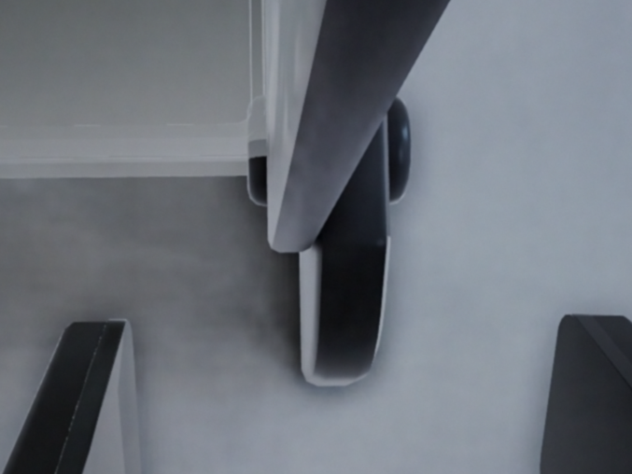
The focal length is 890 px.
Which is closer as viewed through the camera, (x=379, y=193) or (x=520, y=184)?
(x=379, y=193)

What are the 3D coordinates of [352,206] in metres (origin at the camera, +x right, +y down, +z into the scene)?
(0.004, -0.003, 0.088)

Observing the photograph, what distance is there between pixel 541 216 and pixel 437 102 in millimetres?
21

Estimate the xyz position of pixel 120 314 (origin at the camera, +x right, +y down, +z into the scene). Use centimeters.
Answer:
(-2.6, 1.0, 11.6)

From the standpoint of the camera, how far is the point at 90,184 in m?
0.117

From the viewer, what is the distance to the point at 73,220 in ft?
0.382

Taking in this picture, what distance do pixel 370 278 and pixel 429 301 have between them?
31 mm

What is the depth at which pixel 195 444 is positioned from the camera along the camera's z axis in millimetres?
114

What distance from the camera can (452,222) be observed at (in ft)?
0.395

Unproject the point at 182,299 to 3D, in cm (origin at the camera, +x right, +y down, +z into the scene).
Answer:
(-1.8, 0.8, 11.6)

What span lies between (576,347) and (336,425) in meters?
0.040

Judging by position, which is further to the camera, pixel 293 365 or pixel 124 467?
pixel 293 365

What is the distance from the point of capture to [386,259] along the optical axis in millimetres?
90

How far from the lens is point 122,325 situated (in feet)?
0.273

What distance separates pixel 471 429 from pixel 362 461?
1.5 cm

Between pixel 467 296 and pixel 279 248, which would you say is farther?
pixel 467 296

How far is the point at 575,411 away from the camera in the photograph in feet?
0.280

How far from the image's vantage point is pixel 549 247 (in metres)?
0.121

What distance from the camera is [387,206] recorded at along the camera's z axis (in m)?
0.090
